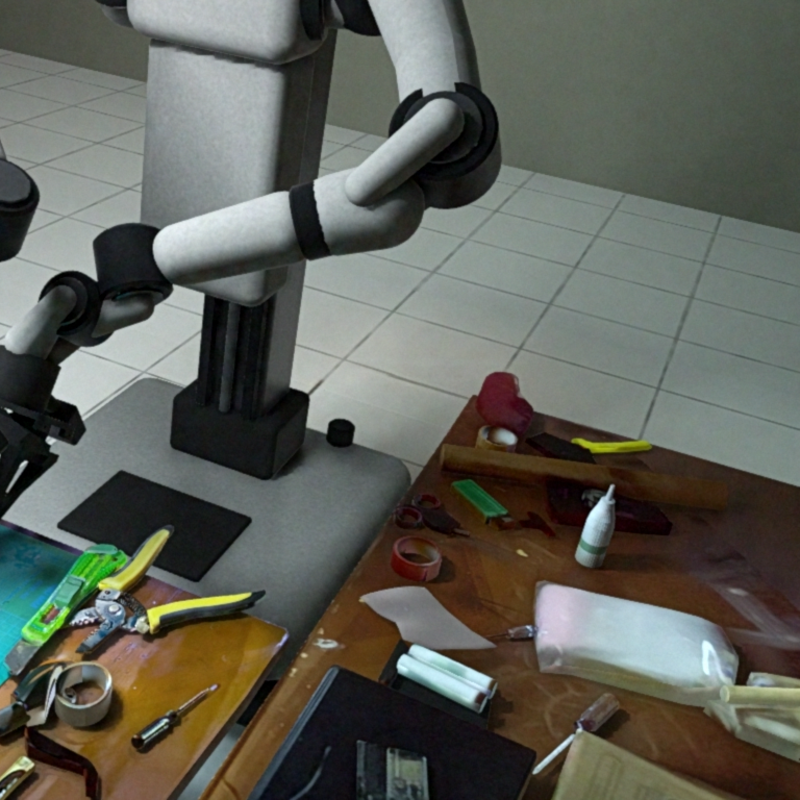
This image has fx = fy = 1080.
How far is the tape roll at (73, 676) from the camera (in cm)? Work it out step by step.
Real size ~ 4.9 cm
Edges: (83, 661), (83, 726)
Size in the image = 726 - 661 = 65 px
Distance = focal length * real size / size in the image = 1080 * 4.9 / 65 = 81.4 cm
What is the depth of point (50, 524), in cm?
134.1
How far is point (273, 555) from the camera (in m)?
1.33
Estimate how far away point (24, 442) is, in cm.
90.5
